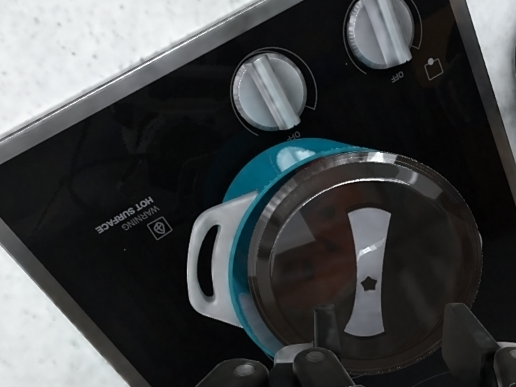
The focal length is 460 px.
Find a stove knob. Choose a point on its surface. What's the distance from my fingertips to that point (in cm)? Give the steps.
Where the fingertips would meet: pixel (388, 325), depth ≈ 17.2 cm
Stove knob: pixel (385, 24), depth ≈ 25.3 cm
Ahead = object depth − fingertip depth = 25.3 − 17.2 = 8.1 cm
Right of the fingertips ≈ 0.9 cm
Down from the fingertips ≈ -15.0 cm
Total distance = √(ahead² + right² + down²) = √(8.1² + 0.9² + (-15.0)²) = 17.1 cm
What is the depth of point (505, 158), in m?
0.329
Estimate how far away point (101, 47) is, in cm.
23.7
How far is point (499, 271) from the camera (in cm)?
35.9
